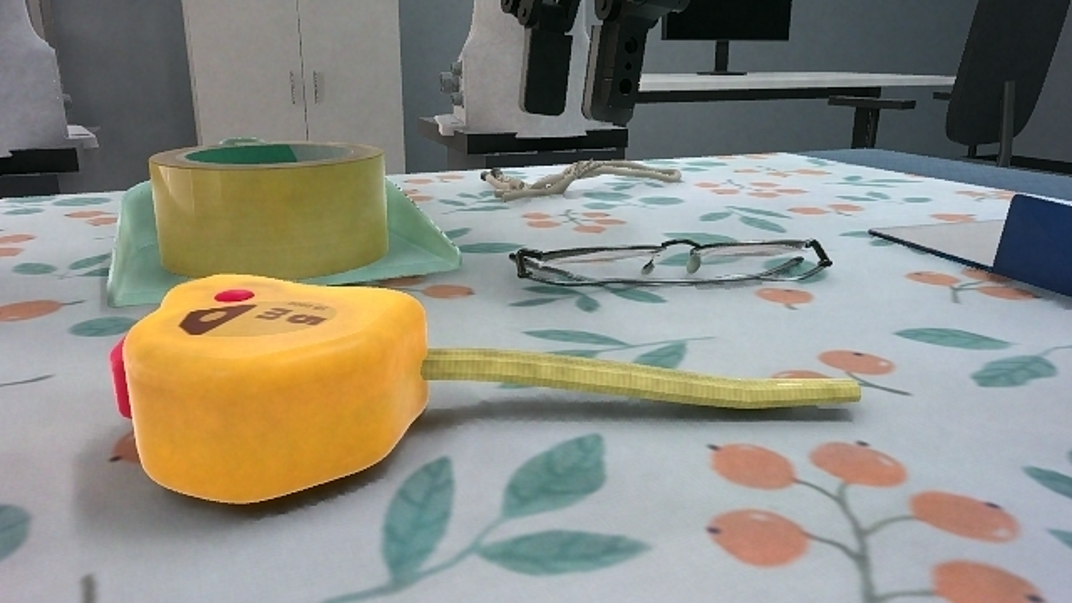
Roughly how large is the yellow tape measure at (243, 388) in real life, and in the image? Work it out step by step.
True size ≈ 7.4 cm
Edge pixels: (113, 388), (428, 388)
Size in the image = 428 - 113 = 315 px
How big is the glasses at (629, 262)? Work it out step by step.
True size ≈ 14.0 cm
Edge pixels: (512, 262), (832, 262)
Size in the image = 832 - 512 = 320 px
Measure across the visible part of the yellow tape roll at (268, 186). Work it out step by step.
True size ≈ 9.7 cm
Edge pixels: (155, 216), (386, 206)
Size in the image = √((386 - 155)² + (216 - 206)²) = 231 px
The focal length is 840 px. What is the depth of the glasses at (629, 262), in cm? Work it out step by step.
Depth = focal length · true size / size in the image = 840 · 14.0 / 320 = 36.8 cm
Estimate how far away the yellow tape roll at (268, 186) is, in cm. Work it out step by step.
Depth = focal length · true size / size in the image = 840 · 9.7 / 231 = 35.3 cm
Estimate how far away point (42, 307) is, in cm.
32.4
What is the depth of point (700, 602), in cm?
15.3
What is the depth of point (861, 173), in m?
0.674
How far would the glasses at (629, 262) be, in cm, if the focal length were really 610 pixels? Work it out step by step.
Depth = focal length · true size / size in the image = 610 · 14.0 / 320 = 26.7 cm
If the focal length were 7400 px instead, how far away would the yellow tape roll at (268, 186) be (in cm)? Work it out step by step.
Depth = focal length · true size / size in the image = 7400 · 9.7 / 231 = 310.7 cm
